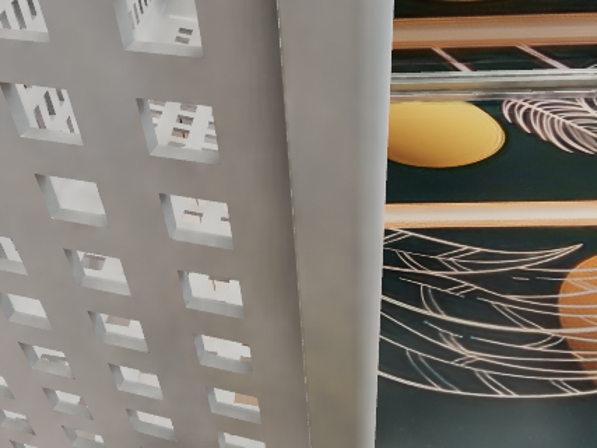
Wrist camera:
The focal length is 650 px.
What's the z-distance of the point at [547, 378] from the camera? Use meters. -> 0.558 m
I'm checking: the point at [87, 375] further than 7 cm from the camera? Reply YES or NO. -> YES
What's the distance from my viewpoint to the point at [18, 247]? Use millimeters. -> 77 mm
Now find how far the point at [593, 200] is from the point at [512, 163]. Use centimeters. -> 10.7 cm
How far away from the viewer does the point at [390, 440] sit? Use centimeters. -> 52.3 cm
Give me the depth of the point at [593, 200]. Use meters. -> 0.732 m
